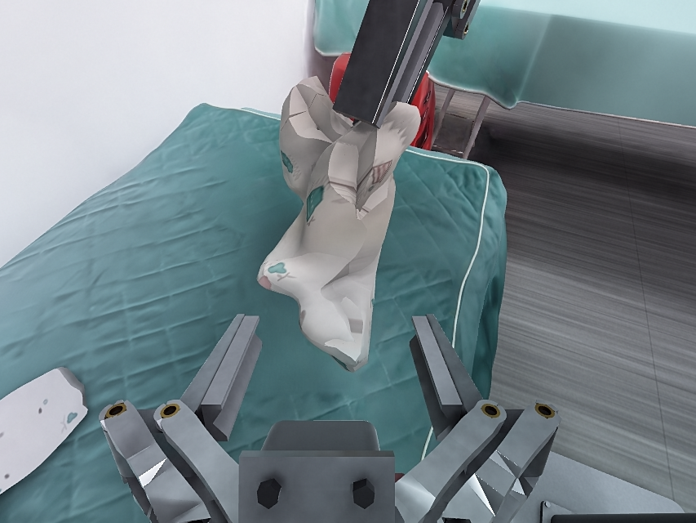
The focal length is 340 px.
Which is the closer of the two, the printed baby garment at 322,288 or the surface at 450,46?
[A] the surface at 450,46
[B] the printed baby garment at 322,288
B
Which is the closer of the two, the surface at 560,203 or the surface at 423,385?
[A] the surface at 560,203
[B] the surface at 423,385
B
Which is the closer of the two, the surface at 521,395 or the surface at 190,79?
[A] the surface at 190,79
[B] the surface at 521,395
A
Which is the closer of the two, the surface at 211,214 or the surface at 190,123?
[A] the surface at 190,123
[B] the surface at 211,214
B
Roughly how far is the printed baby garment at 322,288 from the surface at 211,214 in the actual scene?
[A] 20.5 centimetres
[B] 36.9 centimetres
B
